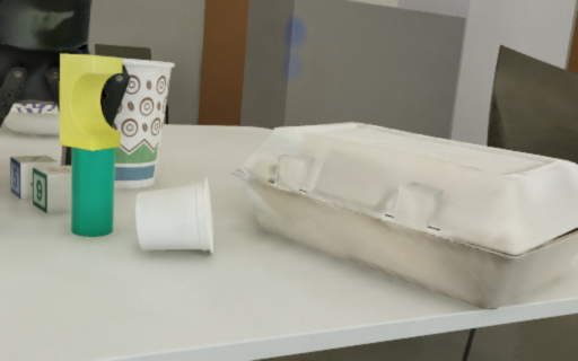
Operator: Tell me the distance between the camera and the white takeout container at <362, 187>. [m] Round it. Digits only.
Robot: 0.39
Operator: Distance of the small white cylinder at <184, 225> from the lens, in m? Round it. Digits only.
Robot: 0.39
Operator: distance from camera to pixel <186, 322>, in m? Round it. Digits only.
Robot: 0.31
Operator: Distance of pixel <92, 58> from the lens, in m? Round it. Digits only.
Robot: 0.40
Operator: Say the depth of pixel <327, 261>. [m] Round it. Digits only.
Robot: 0.42
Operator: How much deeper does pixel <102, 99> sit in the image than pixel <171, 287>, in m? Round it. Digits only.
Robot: 0.16
